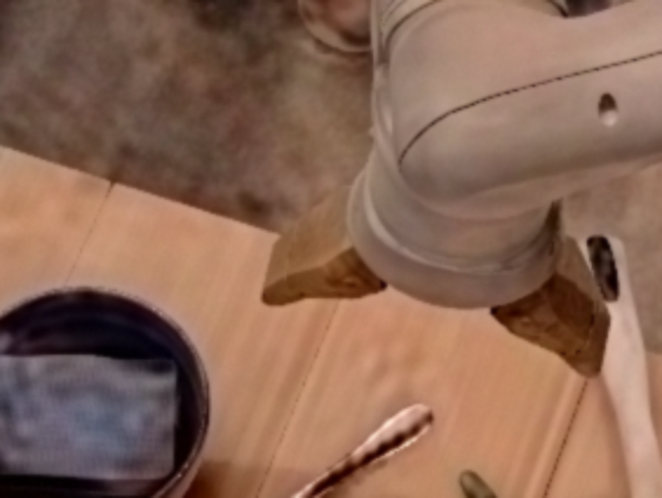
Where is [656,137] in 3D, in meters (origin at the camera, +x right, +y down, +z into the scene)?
(0.127, -0.043, 1.146)

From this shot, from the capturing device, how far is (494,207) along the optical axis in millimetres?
1173

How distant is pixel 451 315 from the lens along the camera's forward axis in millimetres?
1649

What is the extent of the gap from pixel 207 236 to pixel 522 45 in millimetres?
552

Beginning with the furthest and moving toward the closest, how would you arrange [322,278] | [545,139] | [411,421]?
[411,421] → [322,278] → [545,139]

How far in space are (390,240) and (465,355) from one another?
0.361 metres

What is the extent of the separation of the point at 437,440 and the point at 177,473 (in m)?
0.166

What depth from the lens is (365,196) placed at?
1295 millimetres

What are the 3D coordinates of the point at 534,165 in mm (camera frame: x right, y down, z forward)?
(79, -33, 1149)

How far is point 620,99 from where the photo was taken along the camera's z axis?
3.741 feet

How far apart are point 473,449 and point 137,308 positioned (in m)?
0.201

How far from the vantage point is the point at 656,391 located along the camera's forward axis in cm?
162.4

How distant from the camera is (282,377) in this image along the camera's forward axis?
163.3cm

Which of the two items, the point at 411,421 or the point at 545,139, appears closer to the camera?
the point at 545,139

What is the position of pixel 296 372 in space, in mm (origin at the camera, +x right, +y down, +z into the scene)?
(-19, 69, 1634)

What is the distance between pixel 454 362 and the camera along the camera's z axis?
64.36 inches

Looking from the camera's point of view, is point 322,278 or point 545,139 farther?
point 322,278

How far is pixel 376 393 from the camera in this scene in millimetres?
1627

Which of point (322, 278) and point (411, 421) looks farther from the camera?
point (411, 421)

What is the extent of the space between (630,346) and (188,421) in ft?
0.808

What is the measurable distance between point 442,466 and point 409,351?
72 millimetres

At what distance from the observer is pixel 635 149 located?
1149 millimetres

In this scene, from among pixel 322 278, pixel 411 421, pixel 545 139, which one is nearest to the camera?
pixel 545 139
